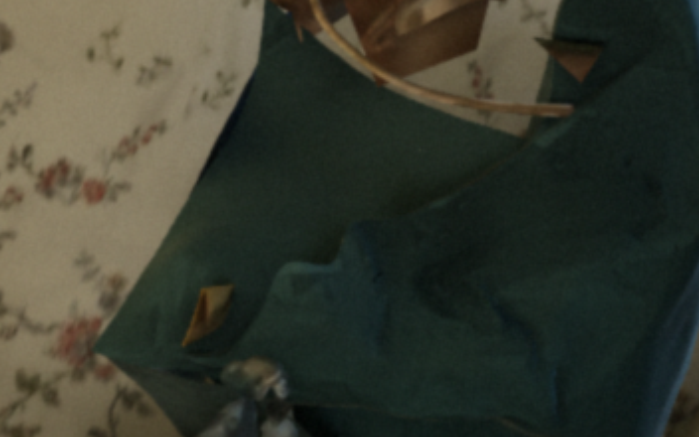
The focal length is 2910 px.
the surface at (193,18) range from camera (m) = 1.8
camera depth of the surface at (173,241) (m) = 1.5
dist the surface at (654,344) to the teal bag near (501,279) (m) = 0.1
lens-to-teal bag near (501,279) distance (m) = 1.4
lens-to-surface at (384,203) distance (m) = 1.5
